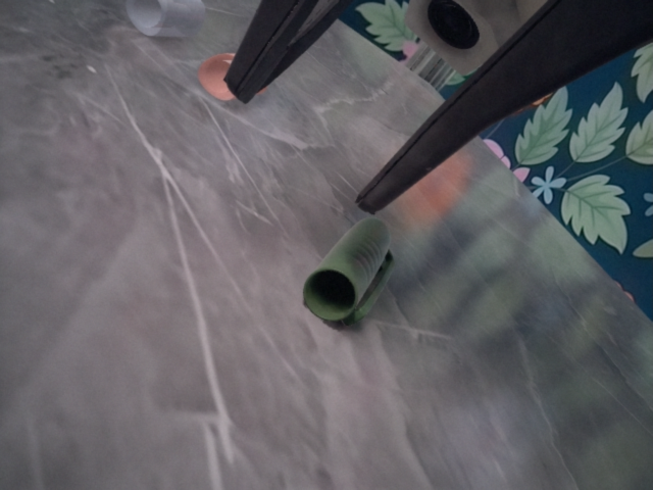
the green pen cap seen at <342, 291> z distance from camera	19.5 cm
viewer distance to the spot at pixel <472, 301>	26.8 cm
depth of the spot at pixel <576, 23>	13.7 cm
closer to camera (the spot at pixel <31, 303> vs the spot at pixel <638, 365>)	the spot at pixel <31, 303>
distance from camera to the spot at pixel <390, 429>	15.9 cm
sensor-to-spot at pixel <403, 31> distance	78.6 cm
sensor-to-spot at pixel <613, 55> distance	13.8 cm
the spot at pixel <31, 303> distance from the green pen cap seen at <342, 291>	9.3 cm
